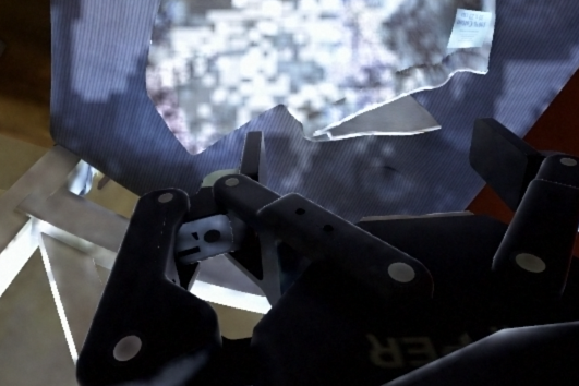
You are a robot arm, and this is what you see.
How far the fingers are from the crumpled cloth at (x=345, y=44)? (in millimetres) 50
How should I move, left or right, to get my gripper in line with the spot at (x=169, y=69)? left
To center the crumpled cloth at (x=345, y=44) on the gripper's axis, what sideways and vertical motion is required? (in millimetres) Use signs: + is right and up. (-3, +33)
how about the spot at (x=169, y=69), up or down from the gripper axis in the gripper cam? up
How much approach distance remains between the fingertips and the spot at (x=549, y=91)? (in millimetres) 124
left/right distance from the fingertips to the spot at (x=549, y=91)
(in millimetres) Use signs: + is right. +173
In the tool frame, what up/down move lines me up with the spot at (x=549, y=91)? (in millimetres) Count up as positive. -21
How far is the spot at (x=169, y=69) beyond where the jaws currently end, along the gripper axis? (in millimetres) 42
